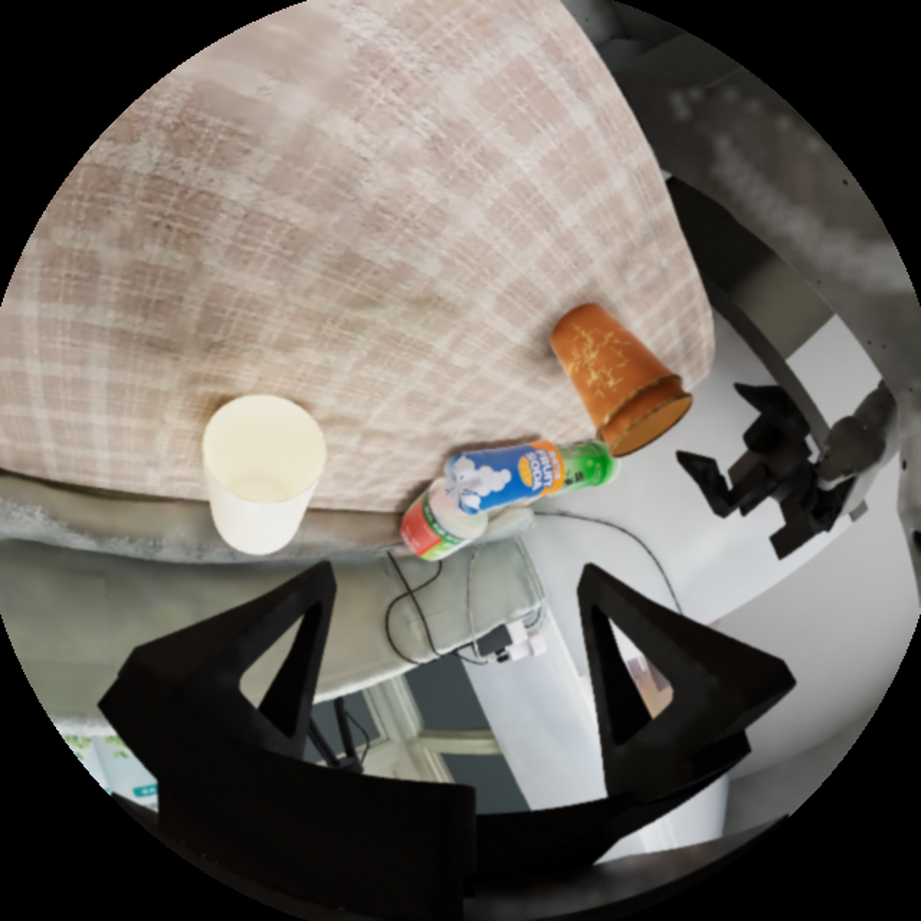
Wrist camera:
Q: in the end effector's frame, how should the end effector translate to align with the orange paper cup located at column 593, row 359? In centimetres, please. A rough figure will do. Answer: right: 9 centimeters; up: 6 centimeters
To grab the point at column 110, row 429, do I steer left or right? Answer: left
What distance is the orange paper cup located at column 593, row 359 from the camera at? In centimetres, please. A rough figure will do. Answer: approximately 20 centimeters
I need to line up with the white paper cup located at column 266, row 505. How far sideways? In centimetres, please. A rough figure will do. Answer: left: 10 centimeters
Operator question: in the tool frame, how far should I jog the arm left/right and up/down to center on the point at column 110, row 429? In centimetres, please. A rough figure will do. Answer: left: 23 centimeters; up: 5 centimeters
